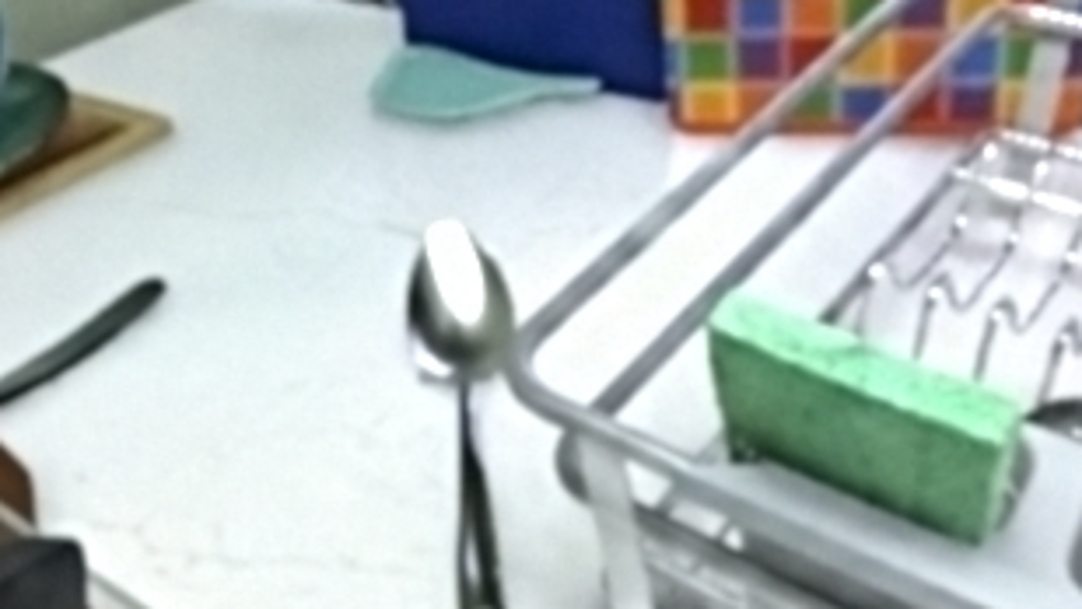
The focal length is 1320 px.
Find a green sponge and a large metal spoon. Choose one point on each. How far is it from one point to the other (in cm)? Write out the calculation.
Green sponge: at (824, 407), depth ≈ 28.7 cm
Large metal spoon: at (463, 348), depth ≈ 59.5 cm
Gap across the image ≈ 9.6 cm
Depth gap = 59.5 - 28.7 = 30.8 cm
Total distance = sqrt(gap across the image^2 + depth gap^2) = sqrt(9.6^2 + 30.8^2) = 32.3 cm
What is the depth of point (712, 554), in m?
0.359
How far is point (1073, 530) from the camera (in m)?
0.296
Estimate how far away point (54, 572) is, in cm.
9.7
